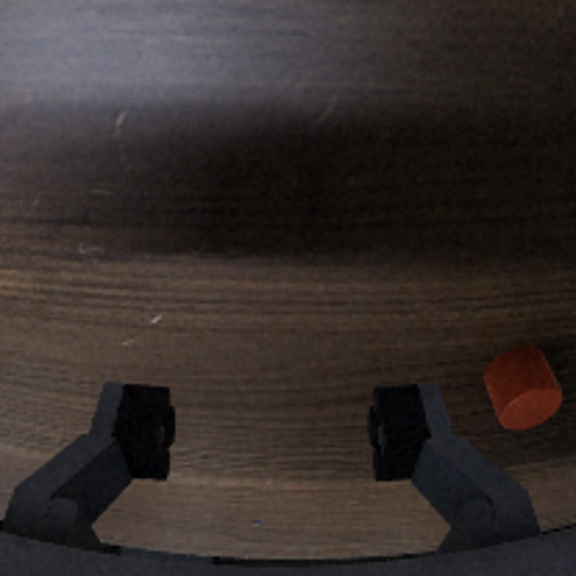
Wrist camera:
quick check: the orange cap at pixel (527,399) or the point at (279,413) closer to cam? the orange cap at pixel (527,399)
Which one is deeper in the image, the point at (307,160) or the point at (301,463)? the point at (301,463)
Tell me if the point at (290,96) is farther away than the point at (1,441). no
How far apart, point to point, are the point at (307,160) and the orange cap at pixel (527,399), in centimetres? about 12.4 cm
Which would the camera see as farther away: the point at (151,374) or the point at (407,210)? the point at (151,374)
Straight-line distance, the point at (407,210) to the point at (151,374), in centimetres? about 11.7 cm
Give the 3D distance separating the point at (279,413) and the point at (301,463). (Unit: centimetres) about 4.3 cm
